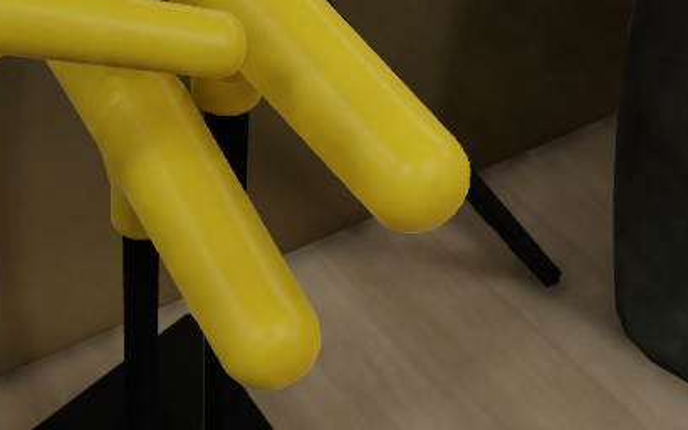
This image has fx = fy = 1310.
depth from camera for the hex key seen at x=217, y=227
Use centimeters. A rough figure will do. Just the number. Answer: 22
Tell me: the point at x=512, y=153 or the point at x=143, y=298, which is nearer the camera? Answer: point at x=143, y=298
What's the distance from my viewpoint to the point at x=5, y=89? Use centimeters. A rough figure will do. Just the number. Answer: 36
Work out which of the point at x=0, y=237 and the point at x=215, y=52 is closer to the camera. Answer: point at x=215, y=52
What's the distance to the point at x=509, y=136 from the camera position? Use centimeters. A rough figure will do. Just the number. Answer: 53
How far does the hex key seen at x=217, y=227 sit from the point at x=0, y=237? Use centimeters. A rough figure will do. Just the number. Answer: 19
